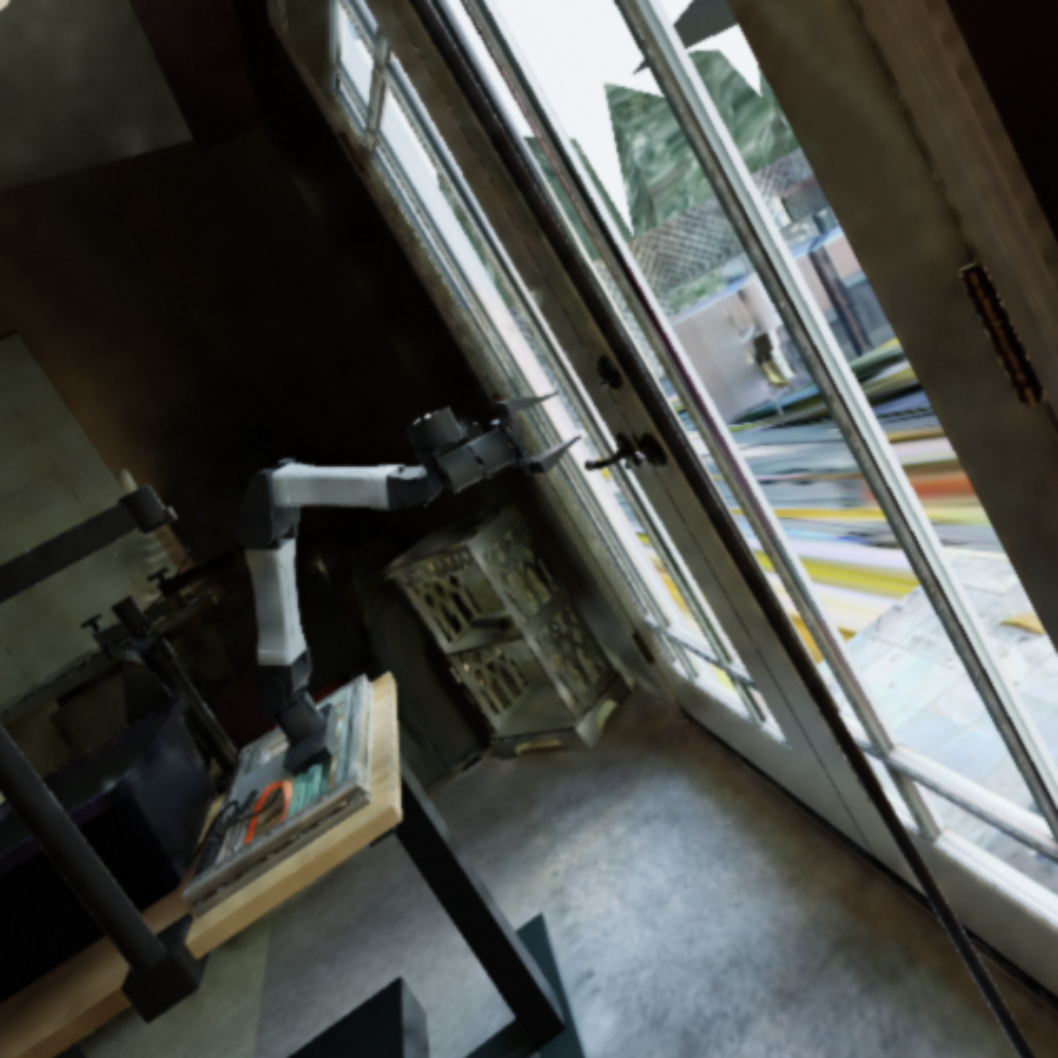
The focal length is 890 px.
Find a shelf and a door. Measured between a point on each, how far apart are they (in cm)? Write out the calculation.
Shelf: at (543, 619), depth ≈ 267.0 cm
Door: at (357, 20), depth ≈ 159.1 cm
Difference across the image ≈ 133.2 cm
Depth difference = 267.0 - 159.1 = 107.9 cm
Total distance = √(difference across the image² + depth difference²) = √(133.2² + 107.9²) = 171.4 cm
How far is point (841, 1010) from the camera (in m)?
1.395
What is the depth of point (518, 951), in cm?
152.9
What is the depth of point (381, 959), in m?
2.184
